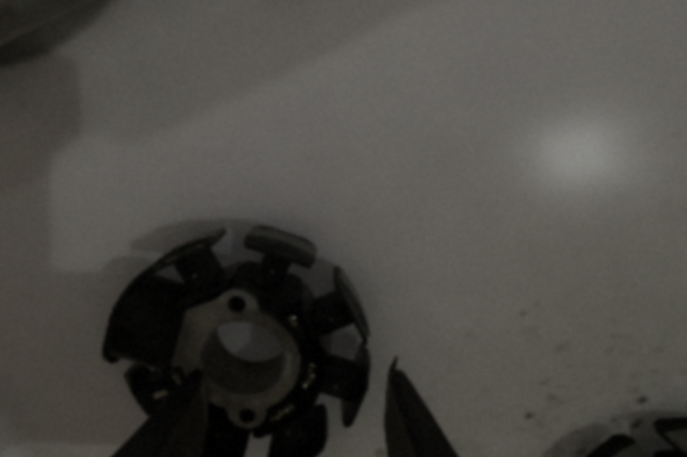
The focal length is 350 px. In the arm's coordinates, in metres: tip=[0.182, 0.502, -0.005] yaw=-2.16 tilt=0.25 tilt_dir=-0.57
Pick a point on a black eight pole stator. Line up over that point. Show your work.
Black eight pole stator: at (266, 294)
Going straight down, the gripper lands at: (303, 342)
Offset right in the image ≈ -0.011 m
Offset up in the image ≈ 0.019 m
Image right, in the arm's axes = (cos(yaw), sin(yaw)) = (cos(-2.16), sin(-2.16)) = (-0.556, -0.831)
Image up, in the arm's axes = (-sin(yaw), cos(yaw)) = (0.831, -0.556)
Move = offset right × image right + offset up × image up = -0.011 × (-0.556, -0.831) + 0.019 × (0.831, -0.556) = (0.022, -0.001) m
Goal = tip + move = (0.182, 0.502) + (0.022, -0.001) = (0.204, 0.501) m
Distance to move = √(0.022² + (-0.001)²) = 0.022 m
Lined up before moving (within 0.02 m)? 0.022 ≥ 0.02, so no
